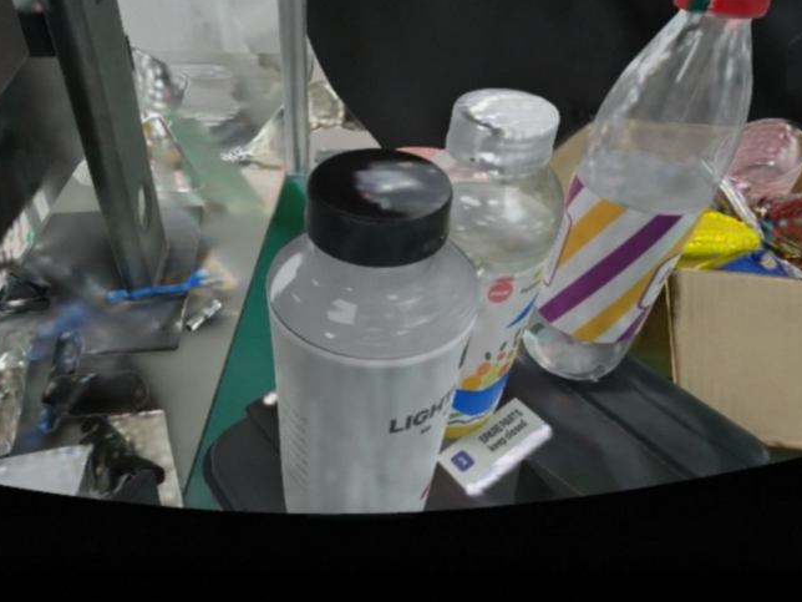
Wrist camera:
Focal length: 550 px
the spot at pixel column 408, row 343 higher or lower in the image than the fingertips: higher
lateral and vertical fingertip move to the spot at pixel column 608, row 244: right by 134 mm, up by 3 mm
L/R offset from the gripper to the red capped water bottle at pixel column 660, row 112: right by 136 mm
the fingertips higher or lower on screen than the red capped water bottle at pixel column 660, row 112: lower
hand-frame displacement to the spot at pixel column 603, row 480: right by 143 mm, down by 117 mm, forward by 114 mm
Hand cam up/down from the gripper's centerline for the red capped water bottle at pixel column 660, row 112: up
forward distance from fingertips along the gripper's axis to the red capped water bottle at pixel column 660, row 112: 138 mm
